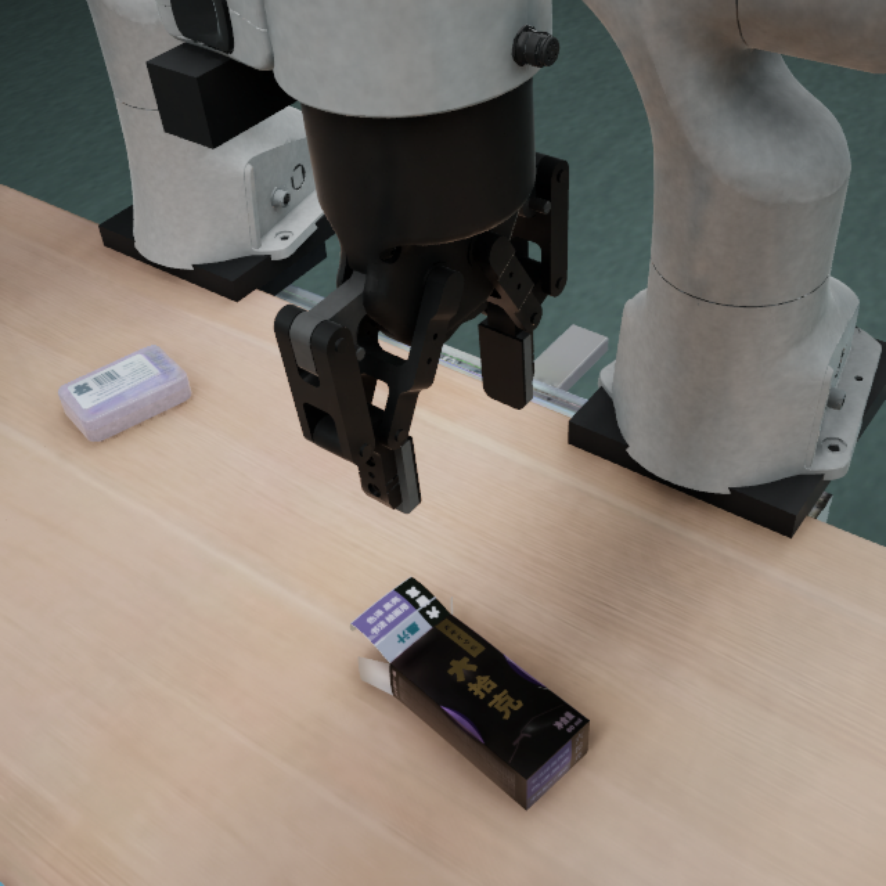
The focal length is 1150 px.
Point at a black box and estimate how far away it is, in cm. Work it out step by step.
Position in the image: (439, 663)
Edge pixels: (371, 606), (561, 777)
Apparent size = √((561 − 371)² + (777 − 606)²) = 256 px
Real size ≈ 14.7 cm
Depth = focal length × real size ÷ apparent size = 1150 × 14.7 ÷ 256 = 66.0 cm
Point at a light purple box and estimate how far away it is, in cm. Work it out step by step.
Position in the image: (108, 410)
Edge pixels: (69, 418), (180, 366)
Apparent size = √((180 − 69)² + (418 − 366)²) = 123 px
Real size ≈ 9.1 cm
Depth = focal length × real size ÷ apparent size = 1150 × 9.1 ÷ 123 = 85.1 cm
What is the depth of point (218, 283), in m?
0.984
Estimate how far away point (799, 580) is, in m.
0.725
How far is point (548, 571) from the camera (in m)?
0.743
